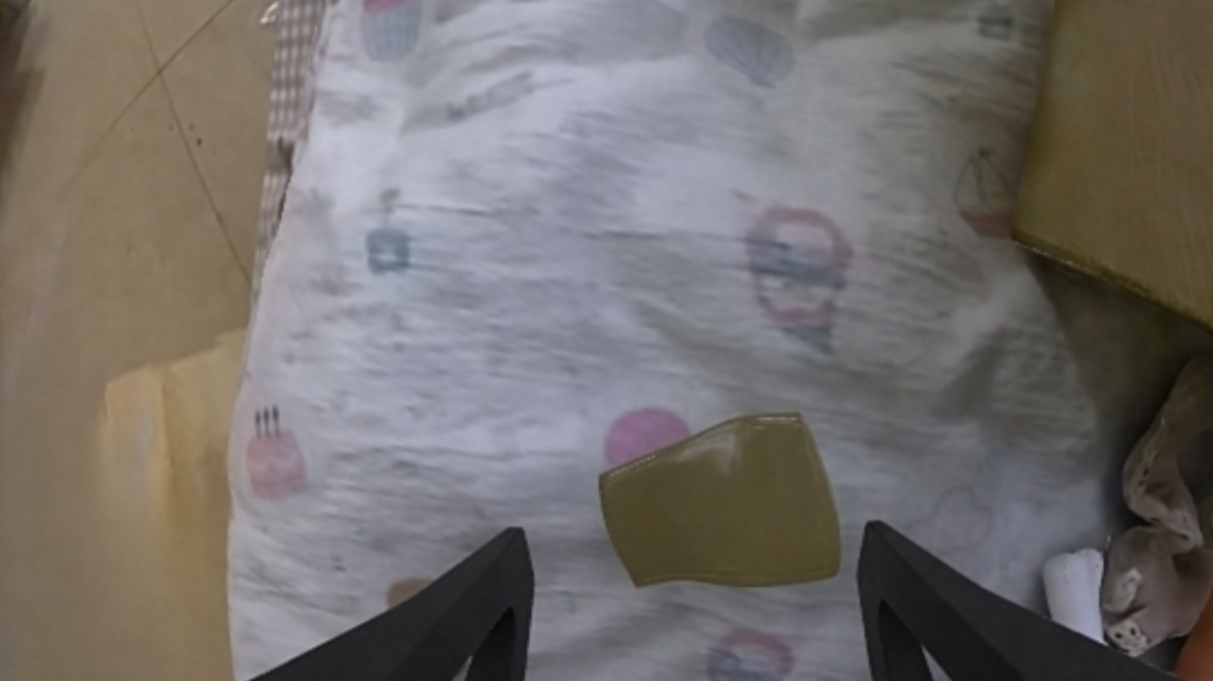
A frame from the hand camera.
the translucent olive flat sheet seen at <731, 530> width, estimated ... 4.6 cm
